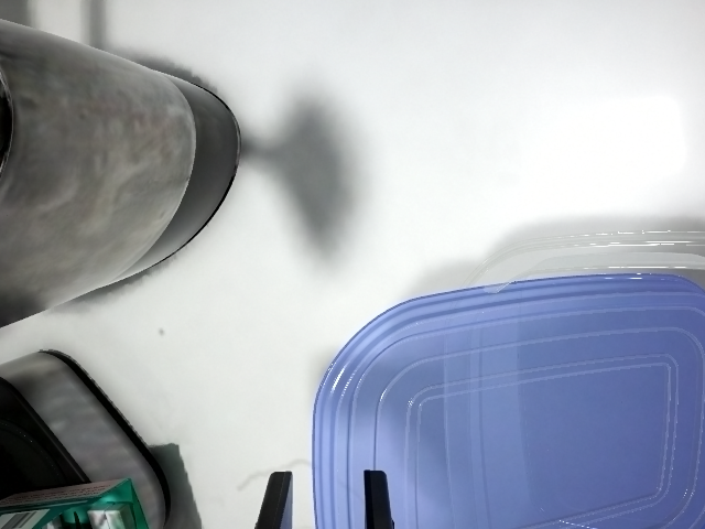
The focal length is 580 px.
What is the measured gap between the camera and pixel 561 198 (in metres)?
0.234

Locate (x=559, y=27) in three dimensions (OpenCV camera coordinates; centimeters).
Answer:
(8.0, -9.2, 22.3)

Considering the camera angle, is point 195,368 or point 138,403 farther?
point 138,403

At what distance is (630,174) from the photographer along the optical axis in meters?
0.223

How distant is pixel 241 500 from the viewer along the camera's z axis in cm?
33.2

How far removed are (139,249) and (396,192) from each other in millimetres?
118

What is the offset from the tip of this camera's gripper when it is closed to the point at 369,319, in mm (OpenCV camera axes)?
(15, -42, 112)

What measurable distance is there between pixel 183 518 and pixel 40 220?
241 mm

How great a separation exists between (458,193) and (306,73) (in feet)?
0.297

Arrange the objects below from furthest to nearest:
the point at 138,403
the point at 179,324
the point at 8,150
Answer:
1. the point at 138,403
2. the point at 179,324
3. the point at 8,150

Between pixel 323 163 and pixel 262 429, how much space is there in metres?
0.149

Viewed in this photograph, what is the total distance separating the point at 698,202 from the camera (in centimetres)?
21.6

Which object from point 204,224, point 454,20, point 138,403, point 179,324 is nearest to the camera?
point 454,20

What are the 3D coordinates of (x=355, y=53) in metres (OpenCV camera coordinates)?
(0.001, -0.094, 0.257)

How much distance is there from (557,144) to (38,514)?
0.970 feet

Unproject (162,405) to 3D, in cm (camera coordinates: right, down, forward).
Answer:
(-11.3, 8.3, 34.3)

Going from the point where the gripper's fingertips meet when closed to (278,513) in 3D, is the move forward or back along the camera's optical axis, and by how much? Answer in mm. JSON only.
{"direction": "back", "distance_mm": 23}

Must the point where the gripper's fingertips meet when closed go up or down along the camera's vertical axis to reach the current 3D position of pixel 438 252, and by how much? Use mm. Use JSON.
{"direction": "up", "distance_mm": 74}

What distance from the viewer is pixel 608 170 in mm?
226

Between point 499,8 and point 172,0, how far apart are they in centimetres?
16.3

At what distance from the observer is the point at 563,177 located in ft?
0.763

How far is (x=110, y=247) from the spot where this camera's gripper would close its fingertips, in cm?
13.4

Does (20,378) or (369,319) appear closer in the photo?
(369,319)

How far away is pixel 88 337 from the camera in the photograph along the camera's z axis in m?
0.357

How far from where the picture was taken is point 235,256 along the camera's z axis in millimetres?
303

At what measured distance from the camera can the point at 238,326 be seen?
1.018 ft
